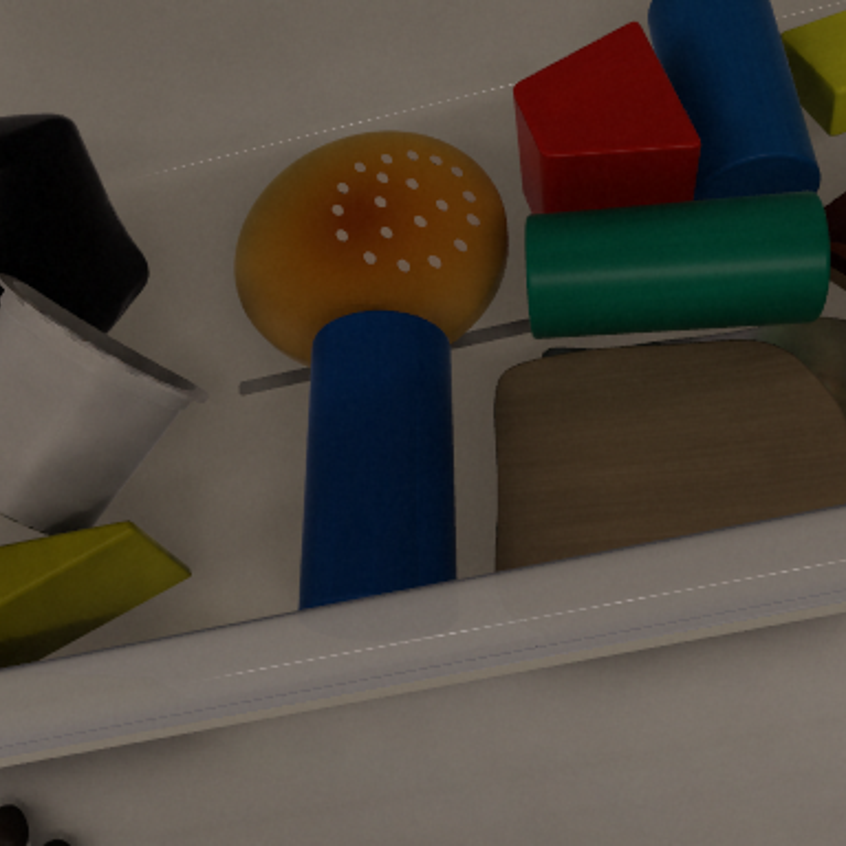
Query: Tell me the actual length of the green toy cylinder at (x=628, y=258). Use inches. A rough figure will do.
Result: 2 inches.
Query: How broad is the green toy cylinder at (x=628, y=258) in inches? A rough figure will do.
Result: 1 inch.
